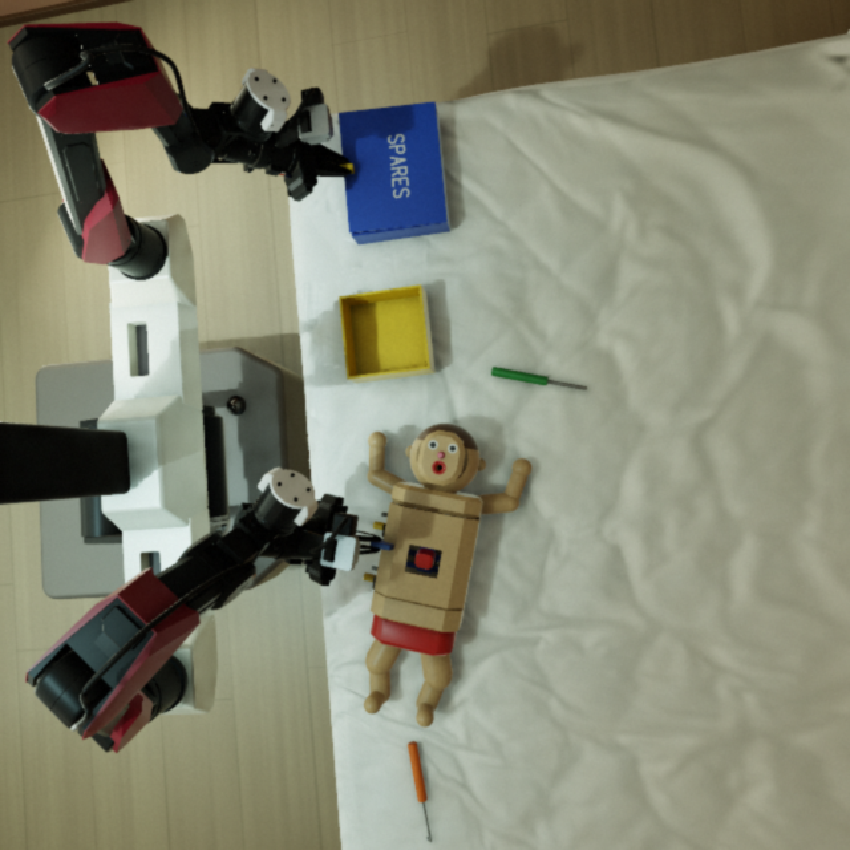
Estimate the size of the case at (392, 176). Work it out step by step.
Real size: about 19.8 cm
Edge pixels: (385, 107), (400, 238)
Apparent size = sqrt((400 - 385)^2 + (238 - 107)^2) = 132 px
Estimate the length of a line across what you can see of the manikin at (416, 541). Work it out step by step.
Real size: about 39.1 cm
Edge pixels: (367, 669), (461, 426)
Apparent size = sqrt((461 - 367)^2 + (669 - 426)^2) = 261 px
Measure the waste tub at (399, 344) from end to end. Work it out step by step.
Real size: about 13.5 cm
Edge pixels: (381, 289), (391, 378)
Apparent size = sqrt((391 - 381)^2 + (378 - 289)^2) = 90 px
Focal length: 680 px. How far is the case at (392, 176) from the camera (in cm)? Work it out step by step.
Depth = focal length * real size / apparent size = 680 * 19.8 / 132 = 102.0 cm
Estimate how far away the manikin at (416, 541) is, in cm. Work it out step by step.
Depth = focal length * real size / apparent size = 680 * 39.1 / 261 = 101.9 cm
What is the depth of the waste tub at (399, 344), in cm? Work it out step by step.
Depth = focal length * real size / apparent size = 680 * 13.5 / 90 = 102.0 cm
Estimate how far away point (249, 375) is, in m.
1.46
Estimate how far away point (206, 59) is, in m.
1.80
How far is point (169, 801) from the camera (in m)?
1.70
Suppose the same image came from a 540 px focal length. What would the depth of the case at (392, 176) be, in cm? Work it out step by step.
Depth = focal length * real size / apparent size = 540 * 19.8 / 132 = 81.0 cm
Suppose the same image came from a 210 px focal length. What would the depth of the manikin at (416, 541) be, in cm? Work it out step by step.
Depth = focal length * real size / apparent size = 210 * 39.1 / 261 = 31.5 cm
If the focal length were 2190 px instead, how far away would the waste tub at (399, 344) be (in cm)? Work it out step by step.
Depth = focal length * real size / apparent size = 2190 * 13.5 / 90 = 328.5 cm
